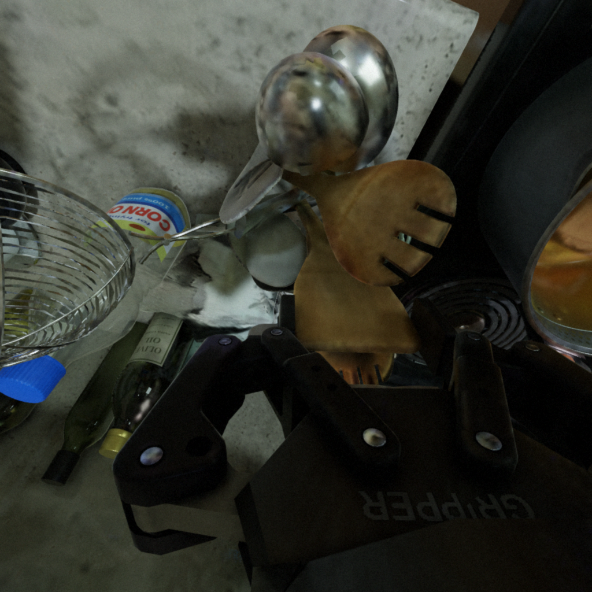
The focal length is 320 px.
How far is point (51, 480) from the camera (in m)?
0.417
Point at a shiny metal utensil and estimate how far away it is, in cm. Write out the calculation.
Position in the image: (319, 107)
Endpoints: (256, 130), (363, 93)
Span in pixels = √((363 − 256)² + (130 − 93)²) = 113 px
Actual span ≈ 5.5 cm
Depth = focal length × actual span / span in pixels = 320 × 5.5 / 113 = 15.6 cm
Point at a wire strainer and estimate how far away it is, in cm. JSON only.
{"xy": [91, 324], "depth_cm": 20.4}
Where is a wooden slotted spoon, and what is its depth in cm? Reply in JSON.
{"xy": [363, 211], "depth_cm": 15.6}
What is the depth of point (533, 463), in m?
0.073
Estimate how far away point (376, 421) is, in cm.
7.5
